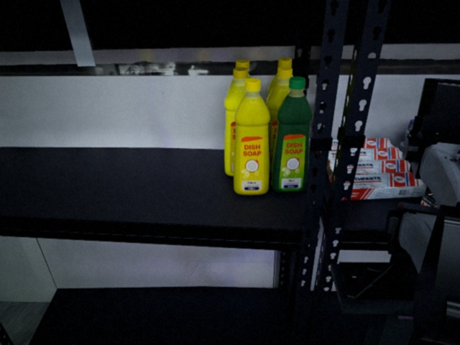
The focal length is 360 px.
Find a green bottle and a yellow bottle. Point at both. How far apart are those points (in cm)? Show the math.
Green bottle: at (294, 108), depth: about 73.7 cm
Yellow bottle: at (249, 164), depth: about 79.7 cm
Difference across the image: about 14.5 cm
Depth difference = 79.7 - 73.7 = 6.0 cm
Total distance = sqrt(difference across the image^2 + depth difference^2) = sqrt(14.5^2 + 6.0^2) = 15.7 cm
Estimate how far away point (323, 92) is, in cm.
57.7
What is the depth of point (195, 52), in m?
0.915
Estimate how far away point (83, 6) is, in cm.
87.9
